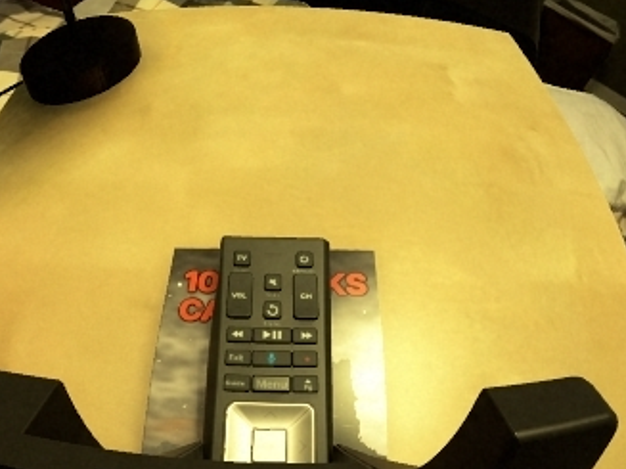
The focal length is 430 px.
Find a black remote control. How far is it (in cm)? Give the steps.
Position in the image: (251, 328)
Opposite edges: (208, 349), (330, 349)
Size in pixels = 330 - 208 = 122 px
True size: about 4.8 cm
Depth = focal length * true size / size in pixels = 430 * 4.8 / 122 = 16.9 cm
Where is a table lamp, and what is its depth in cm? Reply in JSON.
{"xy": [46, 66], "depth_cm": 33.7}
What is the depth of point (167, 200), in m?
0.282
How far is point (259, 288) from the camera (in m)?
0.179
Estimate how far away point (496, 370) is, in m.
0.209
